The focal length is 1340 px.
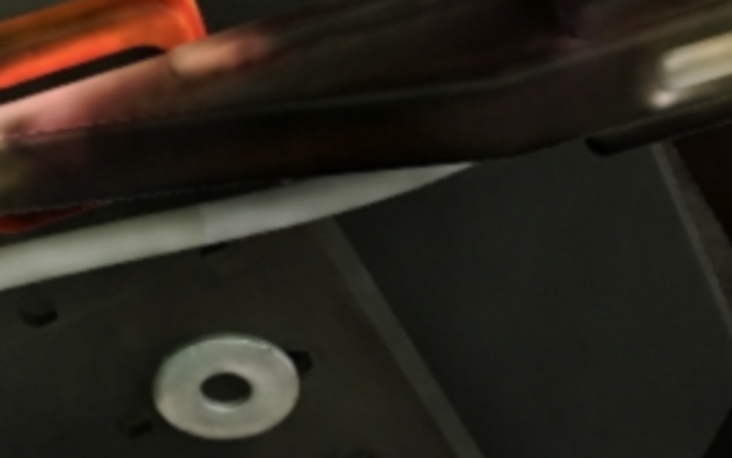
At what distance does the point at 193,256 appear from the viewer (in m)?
0.170

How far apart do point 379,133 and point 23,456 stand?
0.293ft

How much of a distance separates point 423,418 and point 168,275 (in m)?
0.046

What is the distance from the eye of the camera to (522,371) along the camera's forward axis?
209 mm

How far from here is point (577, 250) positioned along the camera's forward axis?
0.636 ft

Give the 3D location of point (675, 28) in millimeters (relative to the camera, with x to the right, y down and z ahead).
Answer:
(27, -18, 121)

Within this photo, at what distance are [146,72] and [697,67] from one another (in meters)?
0.056

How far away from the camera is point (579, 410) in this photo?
8.49 inches

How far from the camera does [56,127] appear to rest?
0.139 meters

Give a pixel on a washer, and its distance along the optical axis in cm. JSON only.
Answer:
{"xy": [270, 363], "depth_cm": 18.0}

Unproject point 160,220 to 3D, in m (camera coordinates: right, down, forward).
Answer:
(-0.023, -0.001, 0.149)

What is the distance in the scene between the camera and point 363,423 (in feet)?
0.636

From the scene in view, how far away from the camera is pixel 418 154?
0.132m

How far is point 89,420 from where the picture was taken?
18.7 cm
